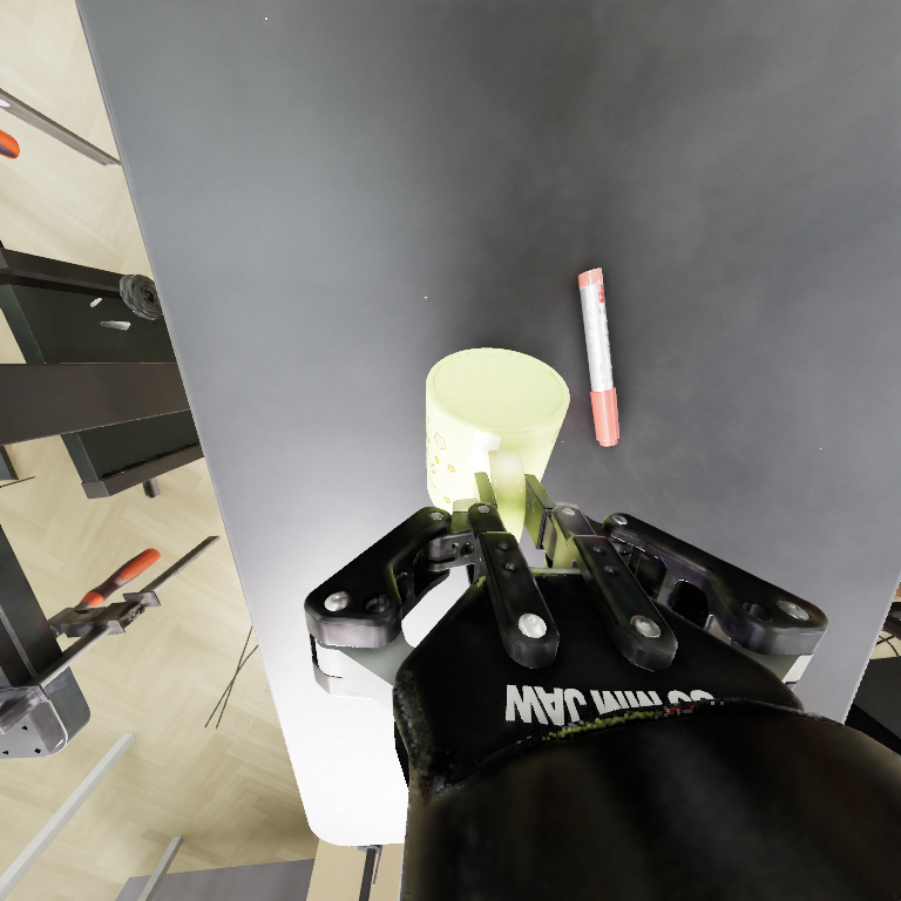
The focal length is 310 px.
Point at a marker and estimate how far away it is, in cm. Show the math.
Location: (591, 325)
Edges: (589, 271), (601, 390)
Apparent span = √((601 − 589)² + (390 − 271)²) = 120 px
Physical span ≈ 9.0 cm
Distance from the camera = focal length × physical span ÷ apparent span = 310 × 9.0 ÷ 120 = 23.2 cm
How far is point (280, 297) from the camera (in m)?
0.249
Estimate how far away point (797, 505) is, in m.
0.308
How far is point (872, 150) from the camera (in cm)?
23.0
